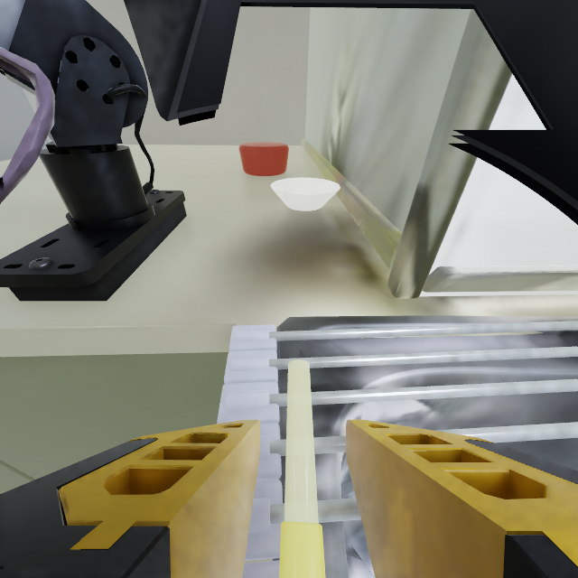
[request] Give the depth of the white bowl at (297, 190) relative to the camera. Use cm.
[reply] About 38.0 centimeters
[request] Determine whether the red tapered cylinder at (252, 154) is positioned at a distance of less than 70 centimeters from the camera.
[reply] Yes
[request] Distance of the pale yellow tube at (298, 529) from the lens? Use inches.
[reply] About 2.8 inches
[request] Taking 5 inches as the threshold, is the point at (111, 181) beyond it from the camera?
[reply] Yes
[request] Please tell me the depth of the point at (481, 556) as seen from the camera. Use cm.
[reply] About 2.7 centimeters
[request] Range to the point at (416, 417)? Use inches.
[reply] About 6.1 inches
